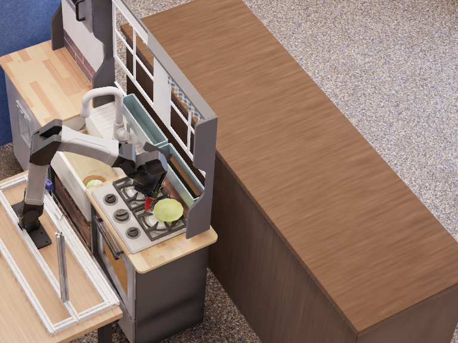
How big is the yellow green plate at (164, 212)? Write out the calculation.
Real size ≈ 9.5 cm
Opposite edges: (153, 208), (183, 211)
Size in pixels = √((183 − 153)² + (211 − 208)²) = 30 px
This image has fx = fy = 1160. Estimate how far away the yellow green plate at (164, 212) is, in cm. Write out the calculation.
Depth = focal length × real size / size in pixels = 1160 × 9.5 / 30 = 367.3 cm
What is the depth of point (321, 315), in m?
3.569
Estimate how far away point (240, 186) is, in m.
3.765
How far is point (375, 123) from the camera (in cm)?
485.2
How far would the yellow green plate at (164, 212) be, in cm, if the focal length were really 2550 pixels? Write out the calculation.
Depth = focal length × real size / size in pixels = 2550 × 9.5 / 30 = 807.5 cm
